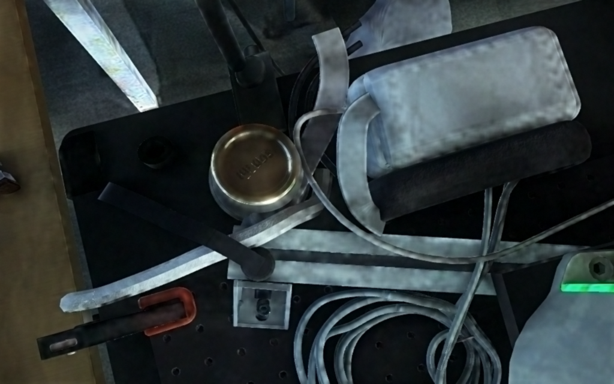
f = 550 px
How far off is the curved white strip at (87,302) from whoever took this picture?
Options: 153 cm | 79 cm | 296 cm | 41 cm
41 cm
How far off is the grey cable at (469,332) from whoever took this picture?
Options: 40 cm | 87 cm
40 cm
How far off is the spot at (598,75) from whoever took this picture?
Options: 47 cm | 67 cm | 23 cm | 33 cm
47 cm
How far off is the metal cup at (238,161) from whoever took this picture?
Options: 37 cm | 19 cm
37 cm
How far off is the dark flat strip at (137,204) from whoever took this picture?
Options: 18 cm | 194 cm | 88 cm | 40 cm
40 cm
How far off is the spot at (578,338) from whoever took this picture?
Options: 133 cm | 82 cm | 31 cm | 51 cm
31 cm
